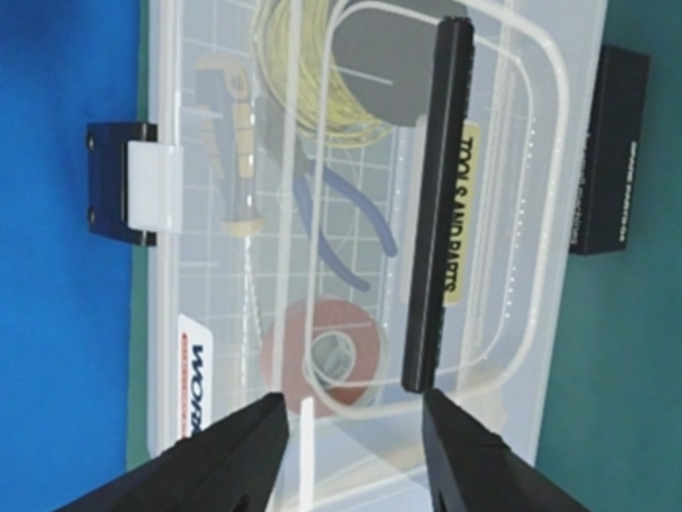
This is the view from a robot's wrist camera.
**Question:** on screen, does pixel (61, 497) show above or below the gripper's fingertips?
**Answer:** Below

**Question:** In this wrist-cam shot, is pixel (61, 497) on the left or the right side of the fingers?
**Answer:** Left

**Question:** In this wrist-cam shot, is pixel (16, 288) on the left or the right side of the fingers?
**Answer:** Left

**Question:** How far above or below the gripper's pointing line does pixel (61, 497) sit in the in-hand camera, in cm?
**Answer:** 14.7 cm down

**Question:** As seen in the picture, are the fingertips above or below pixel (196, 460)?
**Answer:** Above

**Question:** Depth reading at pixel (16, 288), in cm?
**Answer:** About 23.8 cm

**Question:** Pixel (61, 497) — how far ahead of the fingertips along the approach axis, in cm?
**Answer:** About 8.3 cm

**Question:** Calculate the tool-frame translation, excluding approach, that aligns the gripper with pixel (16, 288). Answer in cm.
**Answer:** 16.7 cm left, then 4.0 cm down

